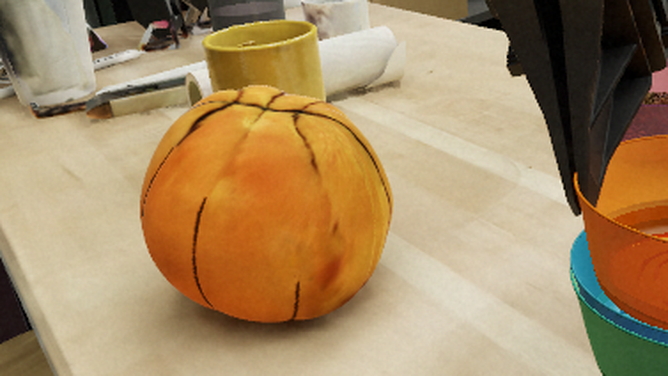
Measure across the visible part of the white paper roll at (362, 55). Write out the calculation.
True size ≈ 5.2 cm
Endpoints: (358, 32), (368, 85)
Apparent size = √((368 - 358)² + (85 - 32)²) = 54 px
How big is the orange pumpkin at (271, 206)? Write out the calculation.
True size ≈ 12.7 cm
Endpoints: (149, 165), (384, 244)
Apparent size = √((384 - 149)² + (244 - 165)²) = 248 px
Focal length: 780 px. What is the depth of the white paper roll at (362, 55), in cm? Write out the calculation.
Depth = focal length × true size / apparent size = 780 × 5.2 / 54 = 75.1 cm
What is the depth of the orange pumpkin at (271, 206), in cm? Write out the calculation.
Depth = focal length × true size / apparent size = 780 × 12.7 / 248 = 39.9 cm
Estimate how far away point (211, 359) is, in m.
0.391
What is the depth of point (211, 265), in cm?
37.3
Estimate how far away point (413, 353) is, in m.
0.381
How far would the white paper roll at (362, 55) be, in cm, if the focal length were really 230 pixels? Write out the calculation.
Depth = focal length × true size / apparent size = 230 × 5.2 / 54 = 22.1 cm
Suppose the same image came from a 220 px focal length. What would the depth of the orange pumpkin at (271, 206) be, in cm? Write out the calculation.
Depth = focal length × true size / apparent size = 220 × 12.7 / 248 = 11.3 cm
